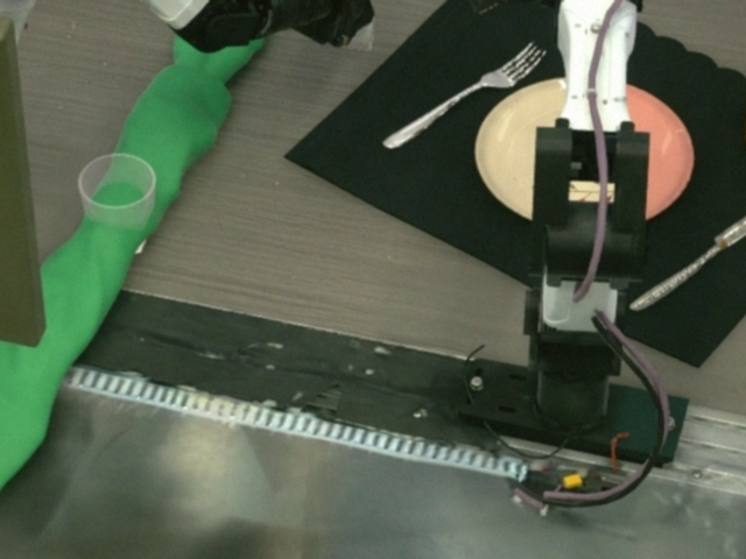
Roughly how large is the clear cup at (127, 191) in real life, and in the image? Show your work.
Actual size ≈ 7.1 cm
Opposite edges: (79, 188), (154, 193)
Size in pixels = √((154 − 79)² + (193 − 188)²) = 75 px
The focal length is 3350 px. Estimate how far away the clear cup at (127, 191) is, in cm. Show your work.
Distance = focal length × actual size ÷ size in pixels = 3350 × 7.1 ÷ 75 = 317.1 cm
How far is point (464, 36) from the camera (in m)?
3.359
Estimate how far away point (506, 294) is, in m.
3.125
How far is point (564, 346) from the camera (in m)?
2.952
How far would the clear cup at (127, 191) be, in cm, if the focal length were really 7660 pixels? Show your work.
Distance = focal length × actual size ÷ size in pixels = 7660 × 7.1 ÷ 75 = 725.1 cm
